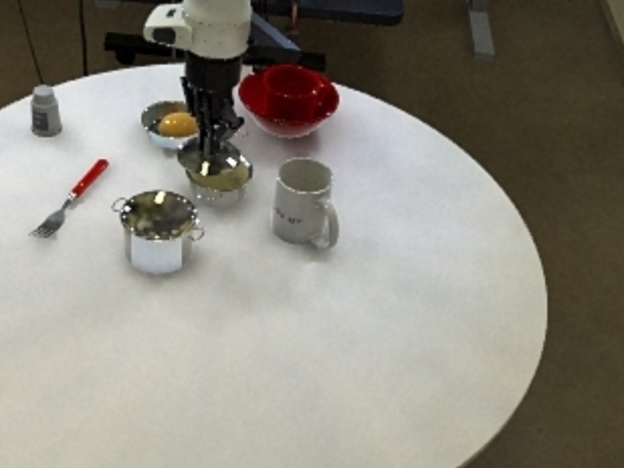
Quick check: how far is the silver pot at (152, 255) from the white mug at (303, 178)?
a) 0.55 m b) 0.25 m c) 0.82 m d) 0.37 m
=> b
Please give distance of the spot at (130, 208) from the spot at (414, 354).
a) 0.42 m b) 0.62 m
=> a
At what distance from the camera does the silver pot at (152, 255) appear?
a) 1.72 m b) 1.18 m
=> b
